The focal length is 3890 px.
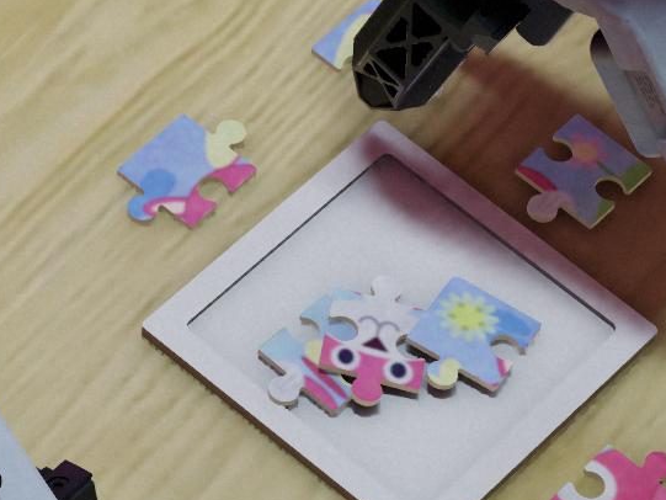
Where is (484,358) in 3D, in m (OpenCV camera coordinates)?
(0.044, 0.032, 1.135)

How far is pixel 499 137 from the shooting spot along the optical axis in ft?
3.91

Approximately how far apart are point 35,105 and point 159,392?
0.359 ft

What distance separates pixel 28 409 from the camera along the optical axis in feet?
3.66

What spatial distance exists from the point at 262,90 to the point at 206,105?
1.9cm

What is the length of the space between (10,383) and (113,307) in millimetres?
41

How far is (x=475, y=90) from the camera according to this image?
3.946 feet

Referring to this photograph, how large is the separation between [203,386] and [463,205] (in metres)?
0.10

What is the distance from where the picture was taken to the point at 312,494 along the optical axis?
1110mm

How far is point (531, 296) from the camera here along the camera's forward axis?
115.6 centimetres

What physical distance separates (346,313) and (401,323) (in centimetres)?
1.7

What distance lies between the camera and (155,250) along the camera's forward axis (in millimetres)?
1154

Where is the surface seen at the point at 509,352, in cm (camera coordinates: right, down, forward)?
(5.2, 3.0, 114.3)

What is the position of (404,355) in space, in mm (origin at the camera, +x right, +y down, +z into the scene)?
(21, 31, 1138)

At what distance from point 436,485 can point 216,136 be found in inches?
5.40

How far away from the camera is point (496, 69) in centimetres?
120.8

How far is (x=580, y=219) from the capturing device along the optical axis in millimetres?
1176

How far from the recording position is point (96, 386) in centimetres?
112.3
